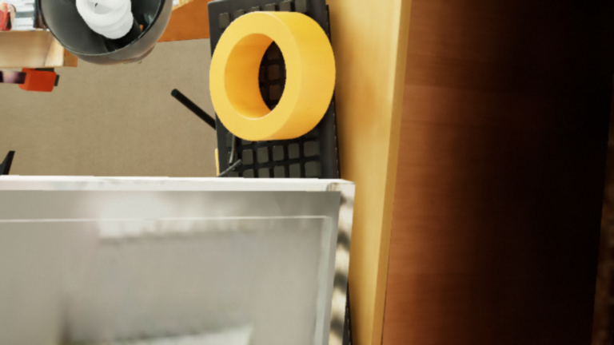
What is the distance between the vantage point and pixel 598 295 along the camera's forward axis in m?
2.34

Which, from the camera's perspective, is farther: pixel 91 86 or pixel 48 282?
pixel 91 86

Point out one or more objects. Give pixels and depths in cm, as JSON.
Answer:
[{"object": "orange tape roll", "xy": [253, 37], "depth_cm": 201.2}]

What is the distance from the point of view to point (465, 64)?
2.09 metres

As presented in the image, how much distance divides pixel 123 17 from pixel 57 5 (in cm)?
7.3

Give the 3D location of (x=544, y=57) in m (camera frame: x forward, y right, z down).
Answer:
(2.208, 0.240, -0.117)

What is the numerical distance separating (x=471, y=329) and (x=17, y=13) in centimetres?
93.8

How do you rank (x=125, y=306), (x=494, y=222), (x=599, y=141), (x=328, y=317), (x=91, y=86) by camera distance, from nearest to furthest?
(x=125, y=306), (x=328, y=317), (x=494, y=222), (x=599, y=141), (x=91, y=86)

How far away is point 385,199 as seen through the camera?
1993 mm

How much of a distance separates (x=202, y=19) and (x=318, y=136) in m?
0.80

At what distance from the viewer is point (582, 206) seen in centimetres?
229.7

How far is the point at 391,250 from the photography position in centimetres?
201.4

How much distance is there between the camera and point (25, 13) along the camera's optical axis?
2.81 metres

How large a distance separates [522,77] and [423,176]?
0.20 metres

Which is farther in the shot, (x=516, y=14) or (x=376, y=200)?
(x=516, y=14)

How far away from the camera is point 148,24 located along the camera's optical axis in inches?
87.52

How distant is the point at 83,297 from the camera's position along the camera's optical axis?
1622mm

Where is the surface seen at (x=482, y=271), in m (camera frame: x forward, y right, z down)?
(2.146, 0.173, 0.098)
